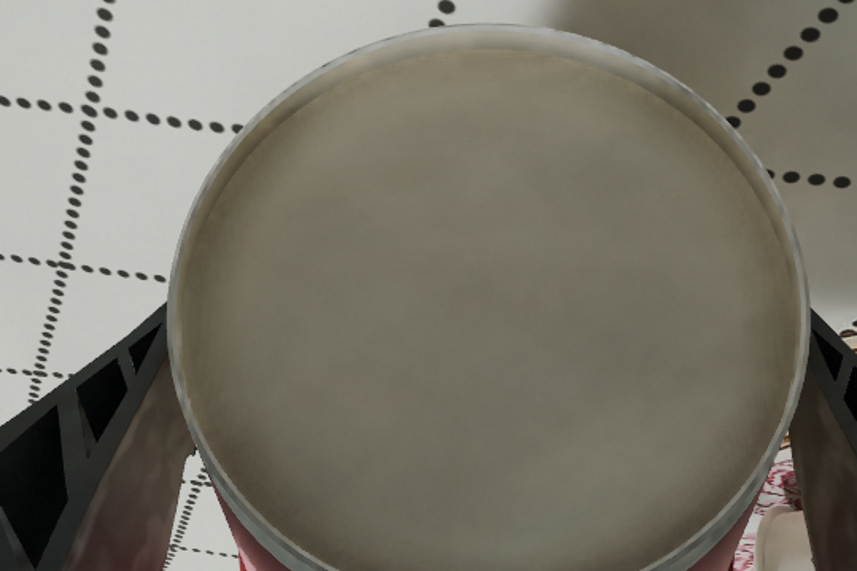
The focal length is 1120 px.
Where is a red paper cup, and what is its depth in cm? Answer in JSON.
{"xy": [407, 438], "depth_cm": 10.7}
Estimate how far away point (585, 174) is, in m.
0.118
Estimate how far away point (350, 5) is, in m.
0.203
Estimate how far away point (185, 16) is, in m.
0.211
